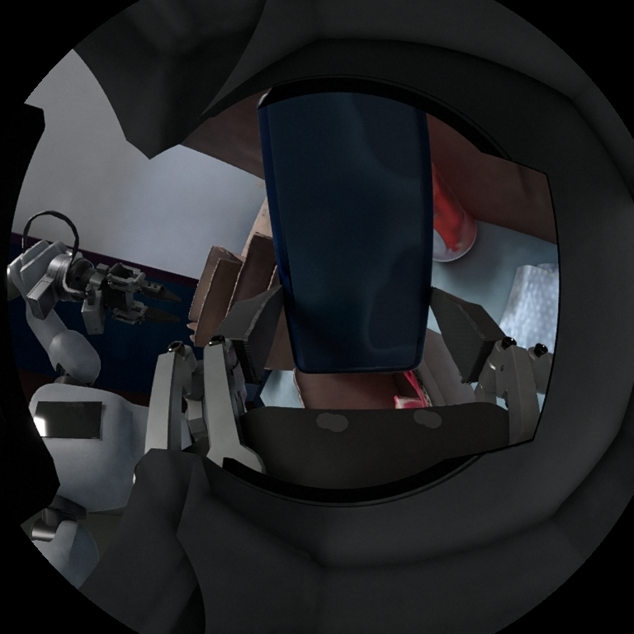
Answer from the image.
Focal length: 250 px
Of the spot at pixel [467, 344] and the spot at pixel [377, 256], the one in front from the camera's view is the spot at pixel [467, 344].
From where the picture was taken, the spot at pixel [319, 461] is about four centimetres away.
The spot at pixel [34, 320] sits thirty-three centimetres from the camera.
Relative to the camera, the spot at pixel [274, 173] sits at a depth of ten centimetres.
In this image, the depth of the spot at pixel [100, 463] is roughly twenty-five centimetres.
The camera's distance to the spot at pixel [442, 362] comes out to twenty-five centimetres.
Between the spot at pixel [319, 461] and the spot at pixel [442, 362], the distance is twenty-five centimetres.
